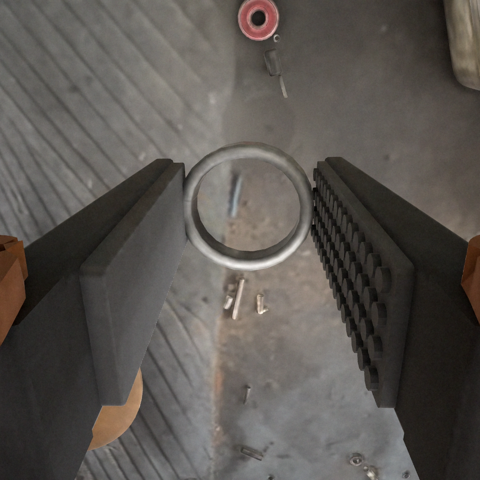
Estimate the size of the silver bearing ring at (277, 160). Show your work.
True size ≈ 3.2 cm
Opposite edges: (183, 210), (314, 201)
Apparent size = √((314 − 183)² + (210 − 201)²) = 131 px
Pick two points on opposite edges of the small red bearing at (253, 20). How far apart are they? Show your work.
True size ≈ 1.9 cm
Opposite edges: (238, 20), (278, 20)
Apparent size = 278 − 238 = 40 px
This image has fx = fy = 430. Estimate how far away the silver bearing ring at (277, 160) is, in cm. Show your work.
Distance = focal length × true size / apparent size = 430 × 3.2 / 131 = 10.5 cm
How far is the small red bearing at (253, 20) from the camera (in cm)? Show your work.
Distance = focal length × true size / apparent size = 430 × 1.9 / 40 = 20.4 cm
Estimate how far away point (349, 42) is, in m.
0.204
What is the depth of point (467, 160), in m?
0.222
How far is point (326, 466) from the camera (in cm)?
30.7
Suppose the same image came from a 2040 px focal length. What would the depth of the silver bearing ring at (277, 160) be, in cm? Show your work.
Distance = focal length × true size / apparent size = 2040 × 3.2 / 131 = 49.8 cm
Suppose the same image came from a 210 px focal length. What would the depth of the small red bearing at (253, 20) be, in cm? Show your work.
Distance = focal length × true size / apparent size = 210 × 1.9 / 40 = 10.0 cm
